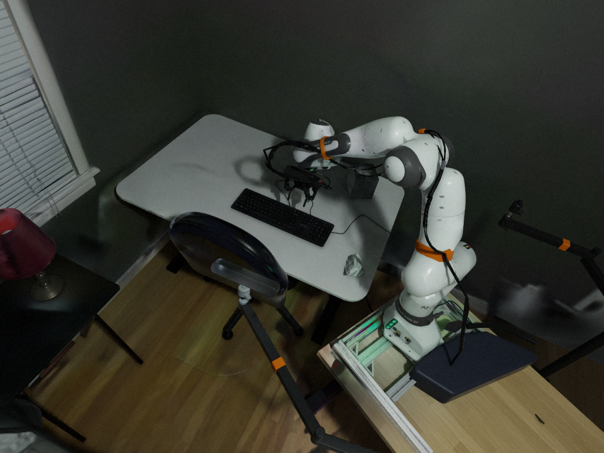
* **the table at pixel (x=22, y=315) or the black keyboard at pixel (x=279, y=219) farther away:** the black keyboard
* **the red lamp at pixel (x=22, y=251) z distance from camera:** 1.11 m
* **the tissue at pixel (x=351, y=268) vs the spot at (x=259, y=444) farther:** the spot at (x=259, y=444)
* **farthest of the spot at (x=447, y=423) and the spot at (x=202, y=368):** the spot at (x=202, y=368)
* **distance camera to the spot at (x=76, y=130):** 1.39 m
